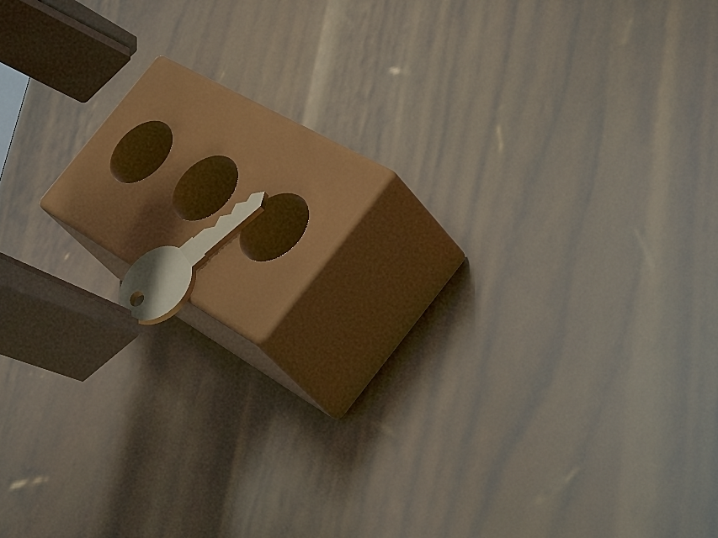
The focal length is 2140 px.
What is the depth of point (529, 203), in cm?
53.0
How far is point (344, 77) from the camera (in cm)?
59.1
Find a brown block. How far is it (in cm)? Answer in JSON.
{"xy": [331, 261], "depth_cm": 50.2}
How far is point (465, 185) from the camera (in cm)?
54.5
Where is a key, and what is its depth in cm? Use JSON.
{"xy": [167, 280], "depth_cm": 52.2}
